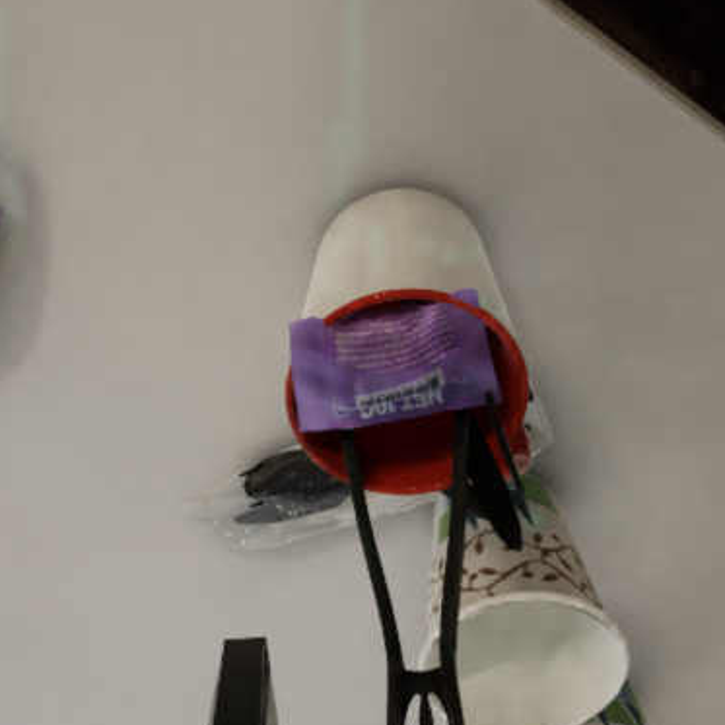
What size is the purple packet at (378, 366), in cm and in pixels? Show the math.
Real size ≈ 7.0 cm
Endpoints: (292, 378), (489, 351)
Apparent size = √((489 − 292)² + (378 − 351)²) = 199 px
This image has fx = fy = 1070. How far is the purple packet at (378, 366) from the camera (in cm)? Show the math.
Distance from the camera = focal length × real size ÷ apparent size = 1070 × 7.0 ÷ 199 = 37.6 cm
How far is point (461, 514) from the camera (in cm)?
37.2
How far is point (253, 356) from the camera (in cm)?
50.6
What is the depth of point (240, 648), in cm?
15.2
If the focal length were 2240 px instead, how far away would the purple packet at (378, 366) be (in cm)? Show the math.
Distance from the camera = focal length × real size ÷ apparent size = 2240 × 7.0 ÷ 199 = 78.8 cm
